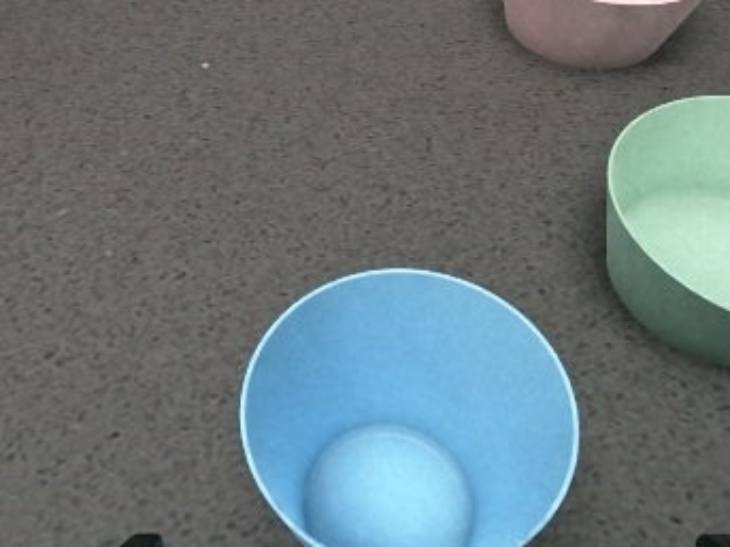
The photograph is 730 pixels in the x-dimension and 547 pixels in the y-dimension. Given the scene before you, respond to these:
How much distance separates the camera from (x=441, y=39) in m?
0.36

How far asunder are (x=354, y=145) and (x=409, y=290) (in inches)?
6.16

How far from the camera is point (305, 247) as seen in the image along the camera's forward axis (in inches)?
10.58

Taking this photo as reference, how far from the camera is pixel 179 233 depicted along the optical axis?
0.27 metres

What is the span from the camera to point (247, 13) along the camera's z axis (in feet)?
1.23

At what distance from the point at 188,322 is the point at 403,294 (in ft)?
0.36

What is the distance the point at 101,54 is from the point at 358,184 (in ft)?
0.56

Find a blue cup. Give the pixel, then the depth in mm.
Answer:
(379, 377), 196 mm

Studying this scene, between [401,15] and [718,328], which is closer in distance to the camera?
[718,328]

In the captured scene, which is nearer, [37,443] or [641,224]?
[37,443]

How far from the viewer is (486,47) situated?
0.36 metres

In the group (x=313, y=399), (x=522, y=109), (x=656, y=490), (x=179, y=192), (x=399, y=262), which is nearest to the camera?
(x=313, y=399)

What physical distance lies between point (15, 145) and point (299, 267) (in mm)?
158

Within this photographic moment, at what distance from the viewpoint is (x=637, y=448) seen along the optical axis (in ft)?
0.72

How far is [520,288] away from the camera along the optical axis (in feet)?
0.85

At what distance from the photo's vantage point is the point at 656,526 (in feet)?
0.67

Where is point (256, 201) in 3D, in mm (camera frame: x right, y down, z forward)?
(-49, -32, 284)

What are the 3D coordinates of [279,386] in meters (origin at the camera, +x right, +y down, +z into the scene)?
(-0.022, 0.030, 0.163)
